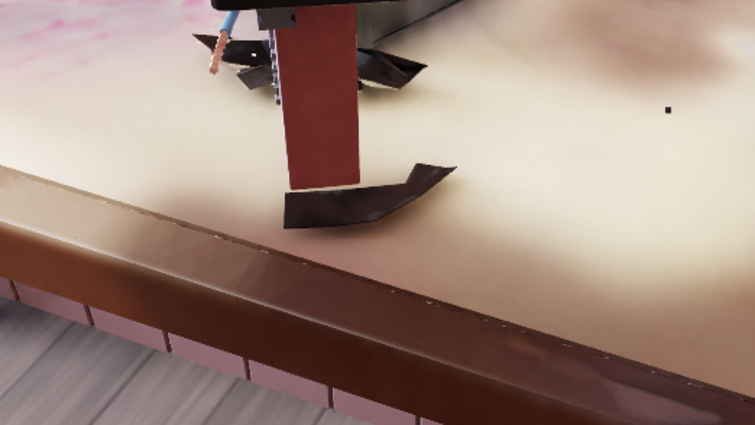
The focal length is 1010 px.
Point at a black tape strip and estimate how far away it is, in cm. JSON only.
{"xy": [342, 207], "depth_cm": 31.2}
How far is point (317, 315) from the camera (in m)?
0.286
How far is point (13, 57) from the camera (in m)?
0.361
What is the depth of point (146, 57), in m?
0.367
